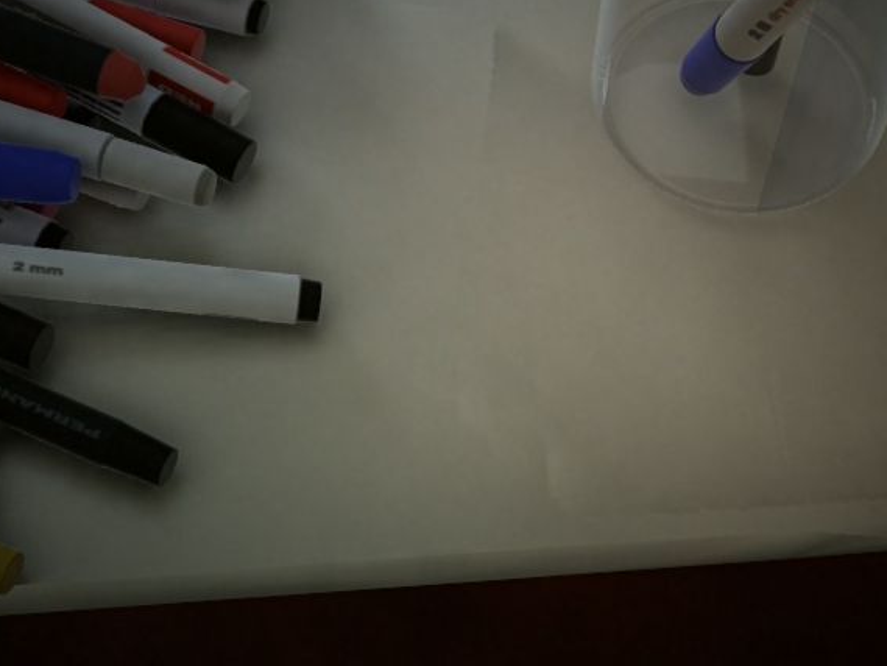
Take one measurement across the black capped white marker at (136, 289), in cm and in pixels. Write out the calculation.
True size ≈ 1.5 cm
Edges: (135, 307), (140, 259)
Size in pixels = √((140 - 135)² + (307 - 259)²) = 48 px
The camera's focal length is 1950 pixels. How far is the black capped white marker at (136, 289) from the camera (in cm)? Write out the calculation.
Distance = focal length × true size / size in pixels = 1950 × 1.5 / 48 = 60.9 cm
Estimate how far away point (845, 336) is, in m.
0.61
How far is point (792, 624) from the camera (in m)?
1.49
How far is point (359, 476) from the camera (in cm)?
58.0
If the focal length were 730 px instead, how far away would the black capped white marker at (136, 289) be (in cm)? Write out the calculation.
Distance = focal length × true size / size in pixels = 730 × 1.5 / 48 = 22.8 cm
